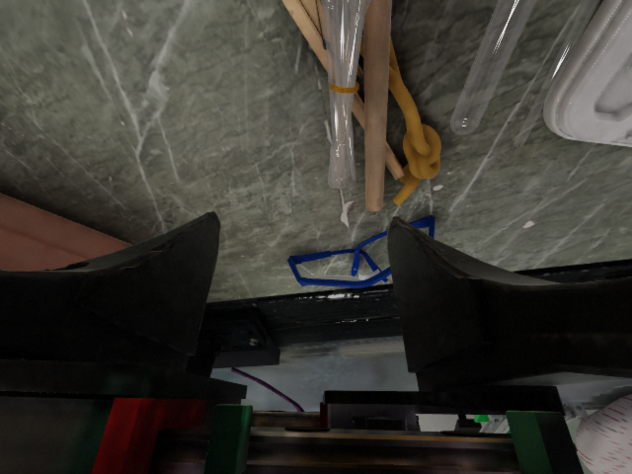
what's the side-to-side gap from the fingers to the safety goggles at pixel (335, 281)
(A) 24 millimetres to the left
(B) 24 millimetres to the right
(B)
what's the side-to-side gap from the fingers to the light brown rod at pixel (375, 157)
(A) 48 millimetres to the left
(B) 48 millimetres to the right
(B)
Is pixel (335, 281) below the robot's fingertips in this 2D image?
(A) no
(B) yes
(B)
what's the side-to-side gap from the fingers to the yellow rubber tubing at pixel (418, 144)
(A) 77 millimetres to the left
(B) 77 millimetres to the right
(B)
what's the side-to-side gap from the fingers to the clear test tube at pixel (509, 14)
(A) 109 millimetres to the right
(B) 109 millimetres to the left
(A)
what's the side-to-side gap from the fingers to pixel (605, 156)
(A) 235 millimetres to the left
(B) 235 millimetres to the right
(B)
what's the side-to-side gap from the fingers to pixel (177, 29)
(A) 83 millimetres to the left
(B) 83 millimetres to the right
(A)
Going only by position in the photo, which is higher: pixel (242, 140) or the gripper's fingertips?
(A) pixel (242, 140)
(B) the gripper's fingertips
(A)
